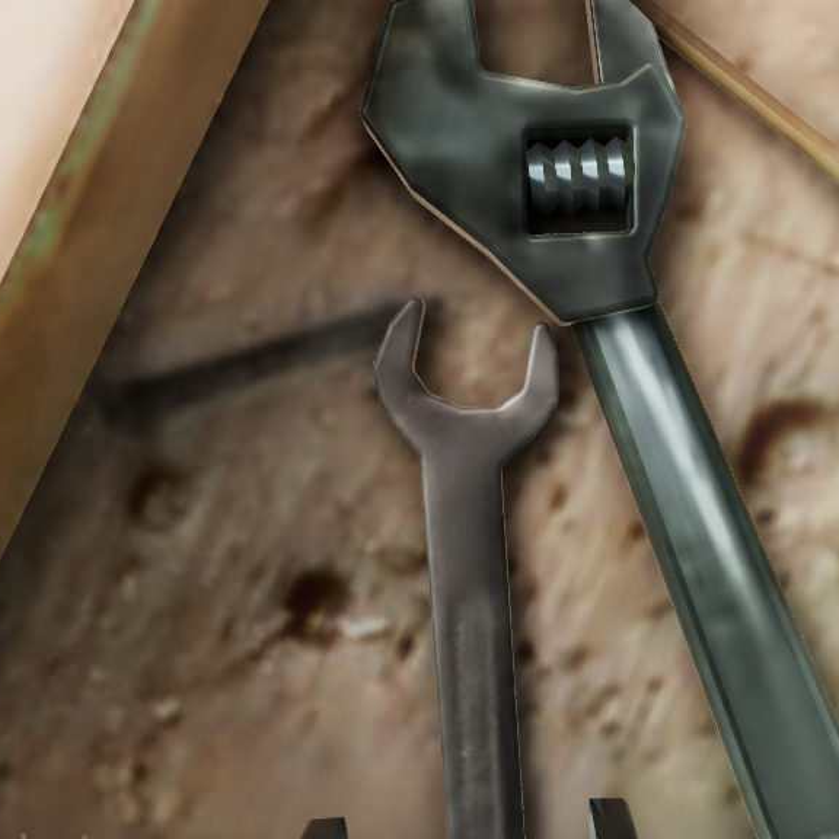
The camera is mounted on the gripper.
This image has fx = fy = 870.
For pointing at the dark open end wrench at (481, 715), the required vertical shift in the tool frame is up.
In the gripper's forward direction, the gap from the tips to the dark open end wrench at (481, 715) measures 1.7 cm.
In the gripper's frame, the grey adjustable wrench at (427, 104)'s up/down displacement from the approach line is 13.6 cm up.
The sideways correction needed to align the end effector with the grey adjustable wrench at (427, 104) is 0.9 cm to the left.
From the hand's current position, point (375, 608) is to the left.
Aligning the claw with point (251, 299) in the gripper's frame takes 4.6 cm to the left and 10.1 cm up.
